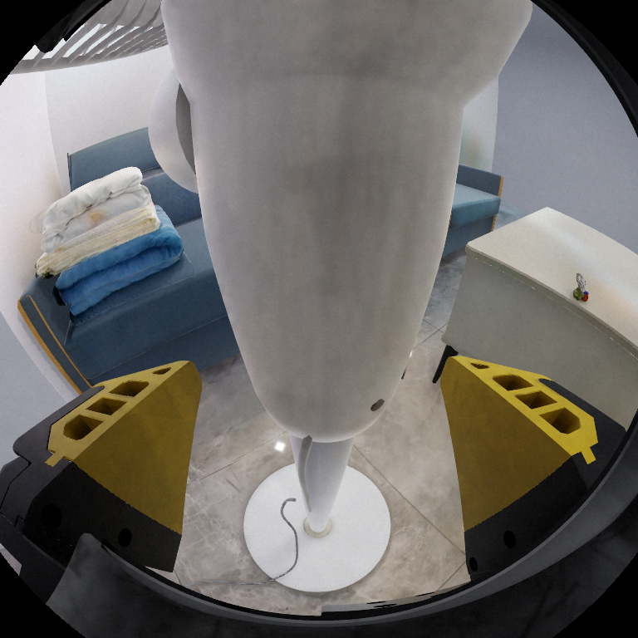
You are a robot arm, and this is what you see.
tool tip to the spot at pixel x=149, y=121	10.1cm
